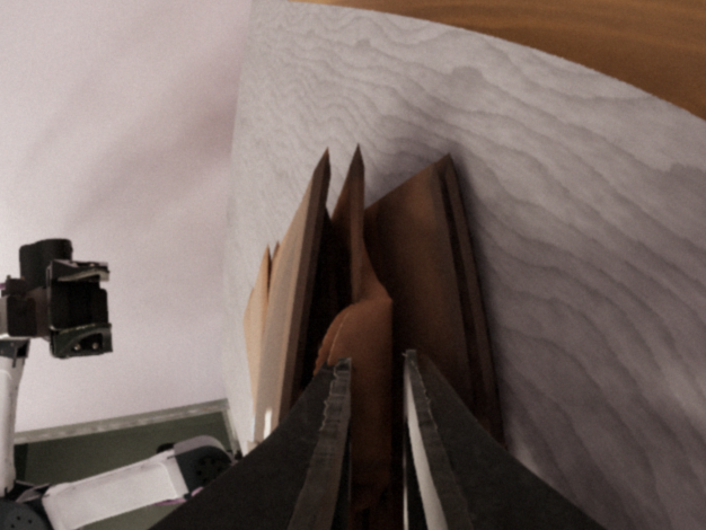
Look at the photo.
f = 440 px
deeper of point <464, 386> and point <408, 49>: point <408, 49>
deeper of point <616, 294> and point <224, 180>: point <224, 180>
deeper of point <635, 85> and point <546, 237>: point <635, 85>
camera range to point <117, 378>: 75.9 cm
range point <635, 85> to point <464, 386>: 12.9 cm
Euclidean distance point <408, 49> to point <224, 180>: 59.5 cm
